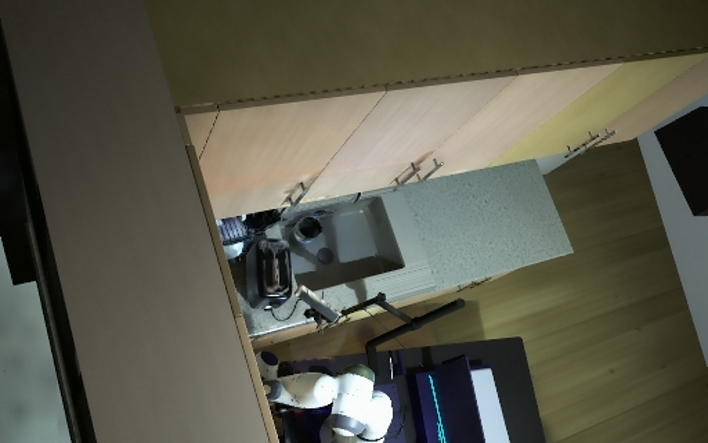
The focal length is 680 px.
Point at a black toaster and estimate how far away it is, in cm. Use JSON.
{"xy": [274, 280], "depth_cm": 260.5}
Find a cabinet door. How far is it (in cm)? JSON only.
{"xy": [390, 134], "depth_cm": 194.1}
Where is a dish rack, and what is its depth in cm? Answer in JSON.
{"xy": [267, 223], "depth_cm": 244.4}
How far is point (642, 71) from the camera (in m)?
2.13
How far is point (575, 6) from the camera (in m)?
2.00
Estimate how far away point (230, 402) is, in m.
1.25
